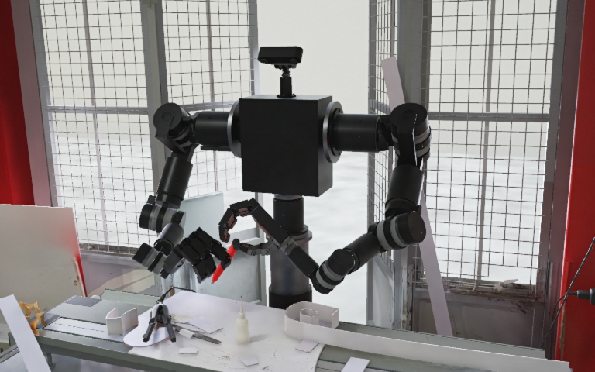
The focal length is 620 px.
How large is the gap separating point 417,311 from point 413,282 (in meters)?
0.145

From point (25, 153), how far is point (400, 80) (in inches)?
70.98

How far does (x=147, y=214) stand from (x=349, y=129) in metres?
0.827

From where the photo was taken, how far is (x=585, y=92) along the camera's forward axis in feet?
6.647

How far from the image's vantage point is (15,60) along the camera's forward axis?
9.324 feet

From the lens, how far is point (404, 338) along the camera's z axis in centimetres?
178.6

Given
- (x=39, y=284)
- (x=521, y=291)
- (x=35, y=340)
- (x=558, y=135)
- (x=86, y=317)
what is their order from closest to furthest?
(x=35, y=340) < (x=86, y=317) < (x=558, y=135) < (x=521, y=291) < (x=39, y=284)

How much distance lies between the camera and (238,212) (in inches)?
72.64

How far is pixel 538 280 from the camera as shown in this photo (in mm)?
2361

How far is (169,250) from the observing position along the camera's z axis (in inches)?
84.49

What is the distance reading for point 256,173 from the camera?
7.302ft

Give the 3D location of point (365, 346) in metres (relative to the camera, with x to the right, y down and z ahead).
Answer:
(0.183, 0.433, 1.662)

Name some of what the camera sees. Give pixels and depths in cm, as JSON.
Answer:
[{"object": "curled orange scrap", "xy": [38, 315], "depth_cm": 181.8}, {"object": "white glue bottle", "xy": [241, 332], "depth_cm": 171.6}, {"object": "white curled strip", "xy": [311, 327], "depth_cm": 171.3}]

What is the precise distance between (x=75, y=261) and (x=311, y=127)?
4.198 ft

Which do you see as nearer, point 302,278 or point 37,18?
point 302,278

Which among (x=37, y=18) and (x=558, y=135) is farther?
(x=37, y=18)

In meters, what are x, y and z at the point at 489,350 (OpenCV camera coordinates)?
(0.530, 0.455, 1.706)

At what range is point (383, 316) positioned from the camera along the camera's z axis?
2872 millimetres
